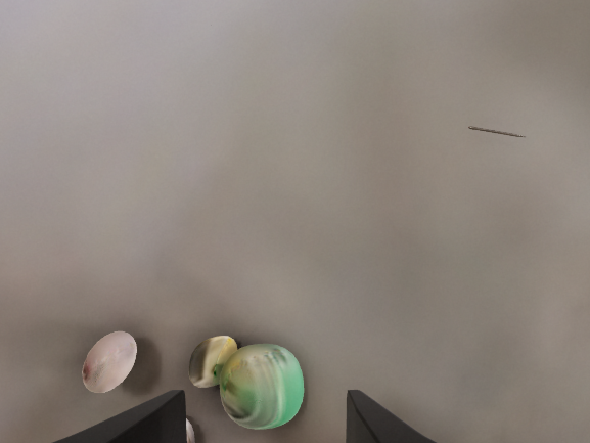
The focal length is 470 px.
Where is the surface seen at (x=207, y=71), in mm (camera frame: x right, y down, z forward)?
(-26, -44, 135)

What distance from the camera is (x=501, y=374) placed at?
0.473 ft

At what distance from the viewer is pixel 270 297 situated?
5.81 inches

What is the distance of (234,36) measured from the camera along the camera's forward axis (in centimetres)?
13.3

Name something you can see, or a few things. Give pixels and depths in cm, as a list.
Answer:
- pink oval bead (112,360): 13.7 cm

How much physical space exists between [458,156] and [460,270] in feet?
0.110

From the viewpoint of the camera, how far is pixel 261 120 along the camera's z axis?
0.455 ft

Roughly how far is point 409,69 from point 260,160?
0.051 meters

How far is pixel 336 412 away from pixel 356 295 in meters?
0.036

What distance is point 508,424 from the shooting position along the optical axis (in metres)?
0.148

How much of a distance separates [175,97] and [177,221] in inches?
1.48

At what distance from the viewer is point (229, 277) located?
0.148 metres

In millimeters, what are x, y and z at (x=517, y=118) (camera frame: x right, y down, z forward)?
(64, -30, 132)

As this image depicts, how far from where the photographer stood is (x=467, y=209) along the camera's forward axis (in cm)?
13.6

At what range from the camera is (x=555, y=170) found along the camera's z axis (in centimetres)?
13.1
